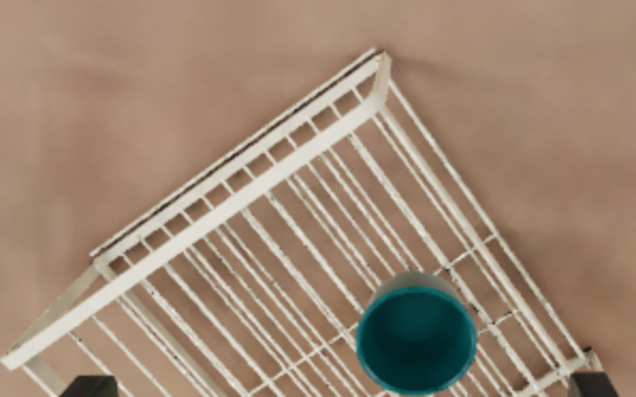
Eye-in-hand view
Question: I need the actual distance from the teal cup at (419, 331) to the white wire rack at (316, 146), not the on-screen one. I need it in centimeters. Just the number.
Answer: 12.8

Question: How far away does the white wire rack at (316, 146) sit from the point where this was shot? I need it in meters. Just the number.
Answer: 0.416

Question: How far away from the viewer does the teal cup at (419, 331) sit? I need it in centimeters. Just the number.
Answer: 46.0

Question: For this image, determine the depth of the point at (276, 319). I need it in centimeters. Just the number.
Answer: 64.3

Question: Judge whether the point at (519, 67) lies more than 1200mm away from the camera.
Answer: nope

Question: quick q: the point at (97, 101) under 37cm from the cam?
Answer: nope

